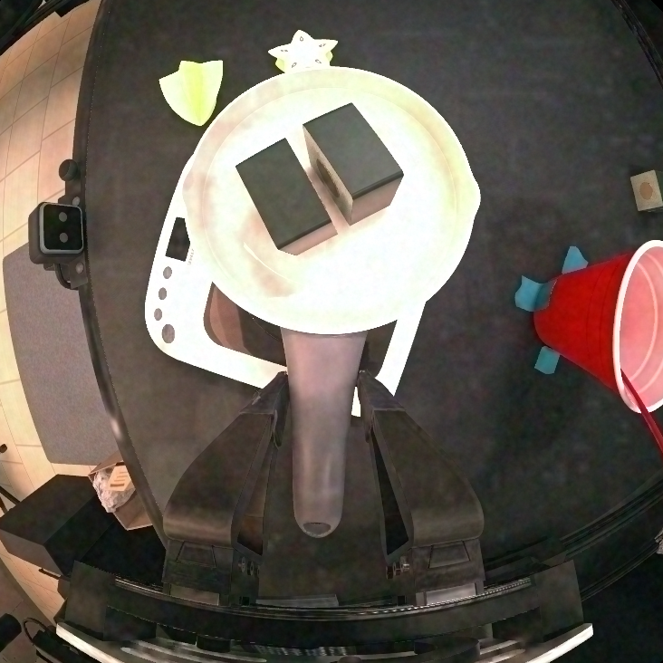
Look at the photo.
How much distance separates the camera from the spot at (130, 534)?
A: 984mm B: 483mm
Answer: A
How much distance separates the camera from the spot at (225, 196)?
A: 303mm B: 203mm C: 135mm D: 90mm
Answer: C
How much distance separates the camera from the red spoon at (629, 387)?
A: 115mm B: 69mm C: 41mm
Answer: A
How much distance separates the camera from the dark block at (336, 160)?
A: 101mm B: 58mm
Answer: A
